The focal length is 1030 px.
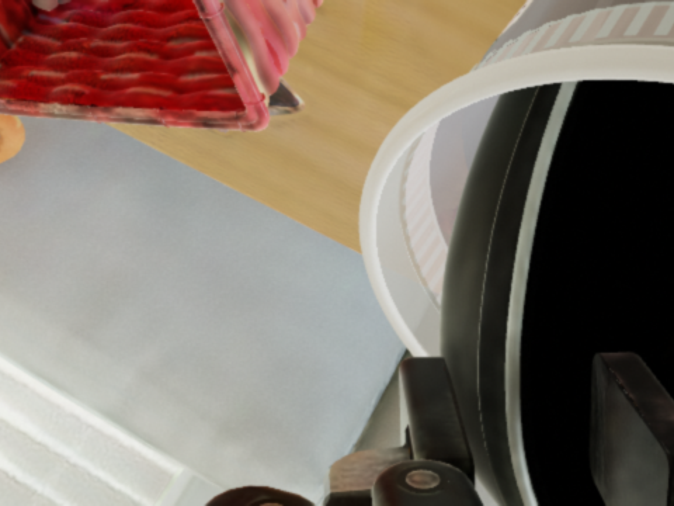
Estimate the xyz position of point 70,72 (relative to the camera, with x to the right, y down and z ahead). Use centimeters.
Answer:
(-8.3, -5.6, 32.2)

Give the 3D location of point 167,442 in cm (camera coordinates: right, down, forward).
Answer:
(-20.4, 22.8, 124.3)

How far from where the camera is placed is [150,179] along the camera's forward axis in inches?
51.37

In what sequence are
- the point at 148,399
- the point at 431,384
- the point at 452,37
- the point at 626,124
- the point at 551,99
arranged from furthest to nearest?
the point at 148,399
the point at 452,37
the point at 626,124
the point at 551,99
the point at 431,384

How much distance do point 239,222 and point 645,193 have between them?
1115 millimetres

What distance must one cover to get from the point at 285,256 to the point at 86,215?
0.252m

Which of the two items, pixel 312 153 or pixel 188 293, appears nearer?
pixel 312 153

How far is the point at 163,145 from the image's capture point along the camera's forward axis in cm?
46.5

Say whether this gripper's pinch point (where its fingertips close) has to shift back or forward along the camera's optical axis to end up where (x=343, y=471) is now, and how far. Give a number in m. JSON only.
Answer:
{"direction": "back", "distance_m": 0.033}

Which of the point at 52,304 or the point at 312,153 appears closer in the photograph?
the point at 312,153

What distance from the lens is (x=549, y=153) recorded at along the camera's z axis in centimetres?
17.2

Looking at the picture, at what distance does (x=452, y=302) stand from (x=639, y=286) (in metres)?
0.040

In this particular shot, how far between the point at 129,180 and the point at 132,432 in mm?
313

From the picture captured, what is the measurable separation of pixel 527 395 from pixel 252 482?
1101 millimetres

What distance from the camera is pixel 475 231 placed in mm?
181

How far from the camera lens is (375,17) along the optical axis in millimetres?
343

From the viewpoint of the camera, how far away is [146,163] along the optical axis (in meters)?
1.312

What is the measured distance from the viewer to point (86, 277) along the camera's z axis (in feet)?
4.098

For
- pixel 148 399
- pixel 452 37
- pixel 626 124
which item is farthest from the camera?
pixel 148 399

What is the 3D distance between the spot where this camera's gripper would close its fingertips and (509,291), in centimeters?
1.9

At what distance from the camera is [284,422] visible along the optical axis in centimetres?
124.3

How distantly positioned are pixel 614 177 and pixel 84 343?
1.083m

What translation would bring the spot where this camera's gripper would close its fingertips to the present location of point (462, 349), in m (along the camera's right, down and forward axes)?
(-0.007, -0.009, 0.011)

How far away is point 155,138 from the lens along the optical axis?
0.464m

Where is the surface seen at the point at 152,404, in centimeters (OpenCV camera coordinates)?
(-22.0, 18.0, 123.0)

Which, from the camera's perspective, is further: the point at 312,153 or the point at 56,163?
the point at 56,163

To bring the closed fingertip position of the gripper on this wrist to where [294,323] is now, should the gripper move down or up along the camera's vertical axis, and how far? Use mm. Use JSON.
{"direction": "down", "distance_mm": 62}
